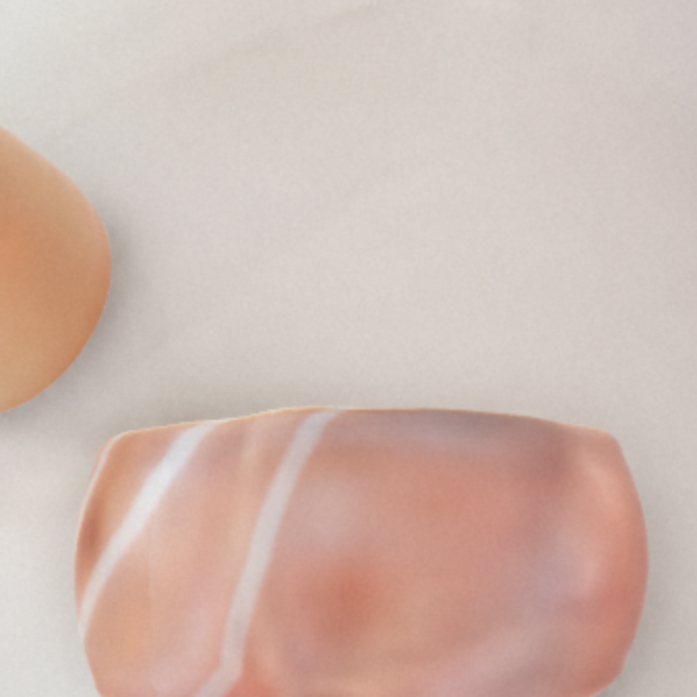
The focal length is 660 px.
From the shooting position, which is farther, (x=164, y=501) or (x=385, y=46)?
(x=385, y=46)

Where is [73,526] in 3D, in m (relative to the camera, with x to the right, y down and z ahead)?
(-0.035, 0.021, 0.076)

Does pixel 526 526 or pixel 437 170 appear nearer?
pixel 526 526

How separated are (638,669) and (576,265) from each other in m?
0.06

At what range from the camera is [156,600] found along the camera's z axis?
5.2 cm

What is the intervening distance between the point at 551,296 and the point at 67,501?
69 mm

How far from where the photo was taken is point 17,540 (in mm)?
75

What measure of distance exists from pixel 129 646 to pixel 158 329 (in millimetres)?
42

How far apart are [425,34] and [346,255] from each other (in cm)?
4.3

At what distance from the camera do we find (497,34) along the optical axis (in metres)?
0.10

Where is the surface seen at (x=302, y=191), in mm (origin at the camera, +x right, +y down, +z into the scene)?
(-6, -22, 89)

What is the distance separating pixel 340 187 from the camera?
90 mm

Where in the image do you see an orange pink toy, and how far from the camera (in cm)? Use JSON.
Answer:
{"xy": [526, 549], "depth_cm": 5.0}

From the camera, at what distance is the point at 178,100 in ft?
0.31

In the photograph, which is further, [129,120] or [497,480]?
[129,120]

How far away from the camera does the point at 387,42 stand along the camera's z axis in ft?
0.32

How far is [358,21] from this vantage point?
0.325ft

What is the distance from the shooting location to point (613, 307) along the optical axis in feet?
0.28
